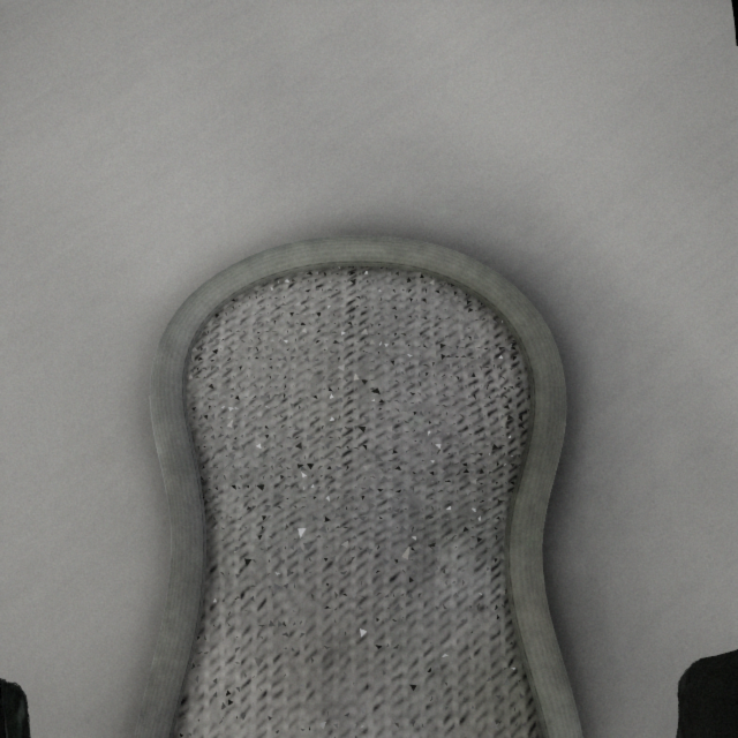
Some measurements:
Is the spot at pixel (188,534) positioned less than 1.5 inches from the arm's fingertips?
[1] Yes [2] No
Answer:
[2]
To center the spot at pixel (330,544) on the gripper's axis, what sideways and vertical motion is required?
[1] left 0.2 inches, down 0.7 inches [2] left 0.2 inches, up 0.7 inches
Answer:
[1]
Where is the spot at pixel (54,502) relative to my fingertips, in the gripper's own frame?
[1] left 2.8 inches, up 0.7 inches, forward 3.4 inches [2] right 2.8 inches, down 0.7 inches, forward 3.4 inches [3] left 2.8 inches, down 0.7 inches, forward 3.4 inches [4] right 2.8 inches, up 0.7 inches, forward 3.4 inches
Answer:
[3]
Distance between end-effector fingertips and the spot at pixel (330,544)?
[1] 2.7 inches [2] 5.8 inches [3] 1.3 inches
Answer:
[1]
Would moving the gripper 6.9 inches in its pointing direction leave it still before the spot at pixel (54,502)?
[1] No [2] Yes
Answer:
[1]
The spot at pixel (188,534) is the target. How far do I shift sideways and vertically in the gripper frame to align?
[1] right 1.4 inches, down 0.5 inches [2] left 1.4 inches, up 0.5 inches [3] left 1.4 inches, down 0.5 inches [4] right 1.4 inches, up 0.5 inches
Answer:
[3]
